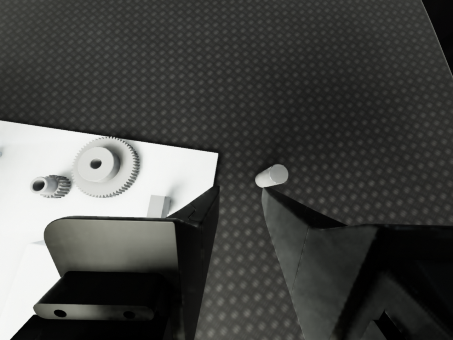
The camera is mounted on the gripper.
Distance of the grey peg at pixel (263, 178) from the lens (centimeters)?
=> 14.8
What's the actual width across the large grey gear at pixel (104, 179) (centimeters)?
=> 6.2
